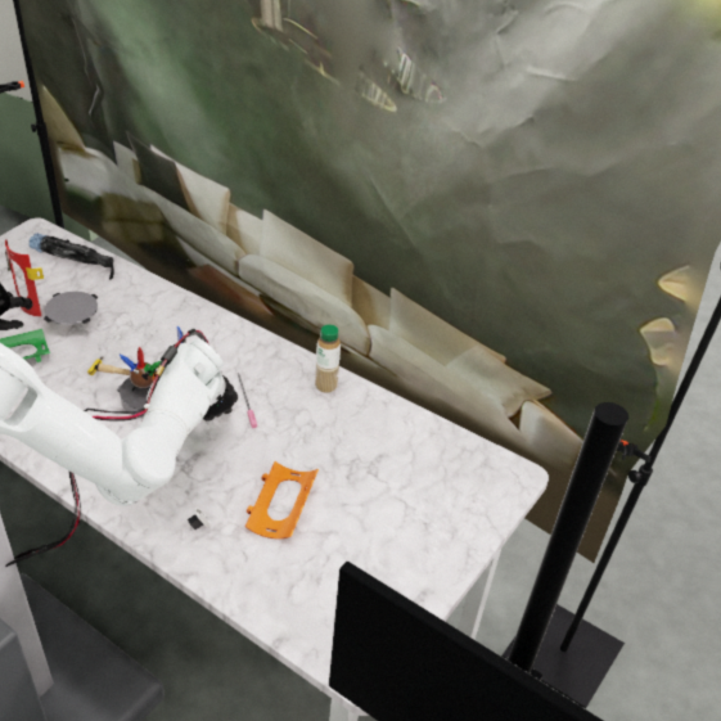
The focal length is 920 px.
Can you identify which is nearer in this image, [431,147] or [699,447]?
[431,147]

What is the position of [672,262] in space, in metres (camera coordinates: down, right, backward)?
(-0.168, 0.539, -1.681)

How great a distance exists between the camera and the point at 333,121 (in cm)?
205.4

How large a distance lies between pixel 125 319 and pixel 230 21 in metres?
0.753

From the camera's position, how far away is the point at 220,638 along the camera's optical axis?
244.4cm

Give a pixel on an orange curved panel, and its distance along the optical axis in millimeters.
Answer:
[260, 522], 1818 millimeters

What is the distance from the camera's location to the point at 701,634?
8.503 ft

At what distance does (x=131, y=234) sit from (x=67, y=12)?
0.712m

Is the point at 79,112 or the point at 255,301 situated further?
the point at 79,112

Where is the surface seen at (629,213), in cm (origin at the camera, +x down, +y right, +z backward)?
(-25.5, 46.6, -168.8)

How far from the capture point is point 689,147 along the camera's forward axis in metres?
1.559

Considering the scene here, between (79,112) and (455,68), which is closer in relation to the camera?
(455,68)

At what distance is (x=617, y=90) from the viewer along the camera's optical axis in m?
1.592

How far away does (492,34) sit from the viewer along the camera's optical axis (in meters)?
1.693

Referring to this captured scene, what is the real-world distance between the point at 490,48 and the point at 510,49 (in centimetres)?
4.3

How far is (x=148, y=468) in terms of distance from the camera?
1.433 meters

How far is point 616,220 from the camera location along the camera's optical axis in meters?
1.710

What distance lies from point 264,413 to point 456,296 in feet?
1.640
